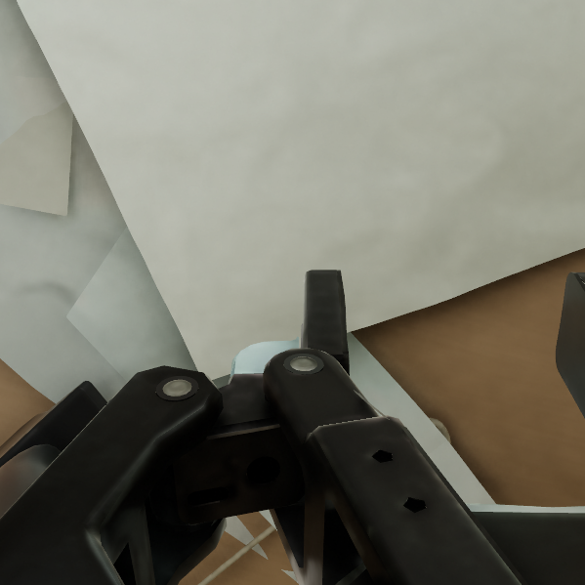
### How far from the tips of my gripper is the white wire hanger located at x=207, y=581? Reply in plain English.
Distance is 18.3 centimetres.

### How far must I translate sideways so my jaws align with the white sheets located at x=18, y=163? Reply in plain English.
Looks like 11.9 centimetres to the left.

### Should the jaws be shifted right to match up with pixel x=217, y=26? Yes or no?
no

